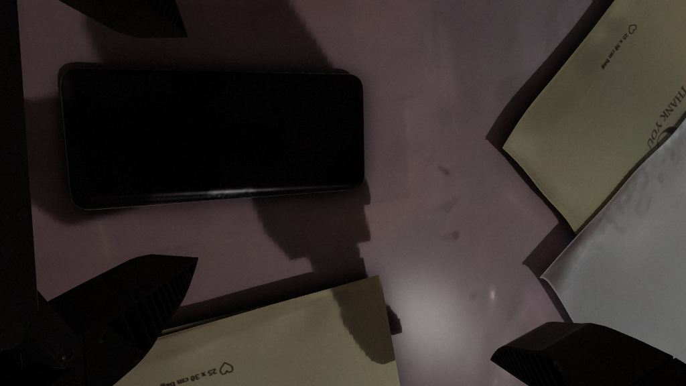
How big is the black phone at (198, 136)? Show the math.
True size ≈ 17.7 cm
Opposite edges: (65, 139), (363, 133)
Apparent size = √((363 - 65)² + (139 - 133)²) = 298 px
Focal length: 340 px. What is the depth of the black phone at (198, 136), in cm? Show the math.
Depth = focal length · true size / apparent size = 340 · 17.7 / 298 = 20.2 cm
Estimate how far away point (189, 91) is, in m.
0.207
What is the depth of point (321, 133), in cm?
22.8
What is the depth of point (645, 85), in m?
0.283
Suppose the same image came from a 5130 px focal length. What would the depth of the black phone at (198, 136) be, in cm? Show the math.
Depth = focal length · true size / apparent size = 5130 · 17.7 / 298 = 304.7 cm
